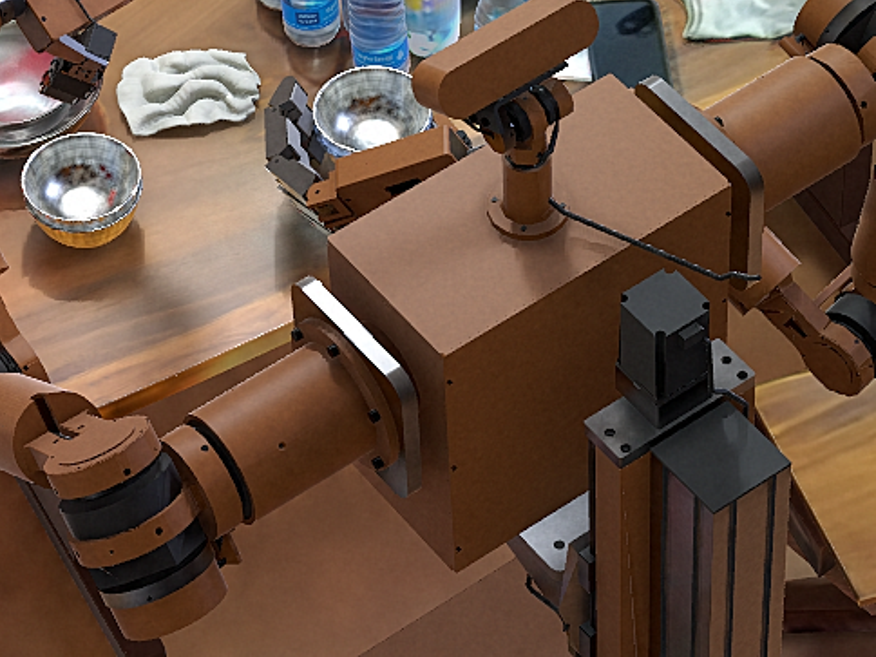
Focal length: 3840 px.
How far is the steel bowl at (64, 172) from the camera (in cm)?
384.0
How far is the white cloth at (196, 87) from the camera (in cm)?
394.7
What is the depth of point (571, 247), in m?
3.113
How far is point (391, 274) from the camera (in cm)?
310.6
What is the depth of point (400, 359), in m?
3.120
